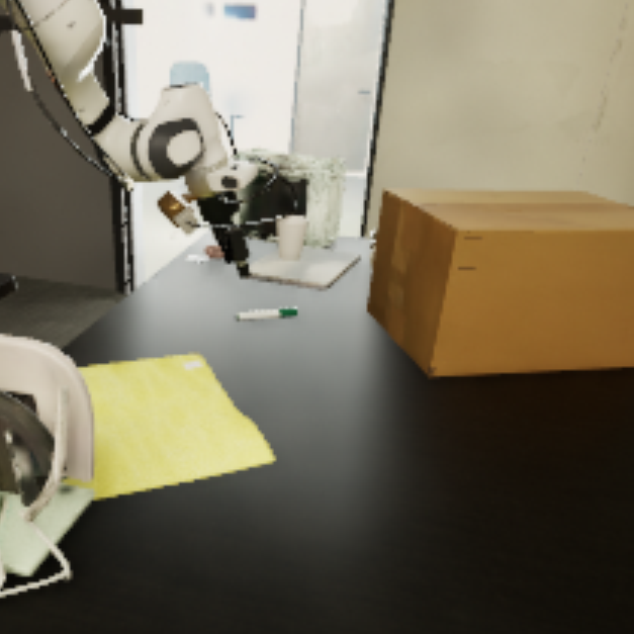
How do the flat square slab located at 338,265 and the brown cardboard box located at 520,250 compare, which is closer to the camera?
The brown cardboard box.
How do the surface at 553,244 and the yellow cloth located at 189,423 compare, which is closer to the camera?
The yellow cloth located at 189,423.
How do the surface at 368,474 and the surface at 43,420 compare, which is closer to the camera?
The surface at 43,420.
